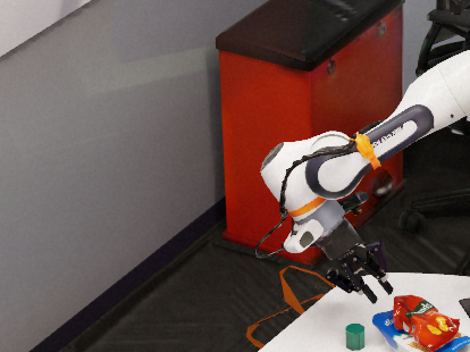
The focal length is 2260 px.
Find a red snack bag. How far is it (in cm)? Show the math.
Location: (410, 318)
Opposite edges: (394, 305), (451, 339)
Apparent size = √((451 - 394)² + (339 - 305)²) = 66 px
Physical size ≈ 12.9 cm
Distance = focal length × physical size / apparent size = 2260 × 12.9 / 66 = 441.7 cm
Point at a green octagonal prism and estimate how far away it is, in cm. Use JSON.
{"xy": [352, 341], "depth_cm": 437.6}
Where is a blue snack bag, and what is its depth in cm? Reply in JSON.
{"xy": [402, 341], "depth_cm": 435.6}
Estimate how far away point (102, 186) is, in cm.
576.5
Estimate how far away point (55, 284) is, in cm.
567.4
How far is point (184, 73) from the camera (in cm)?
599.1
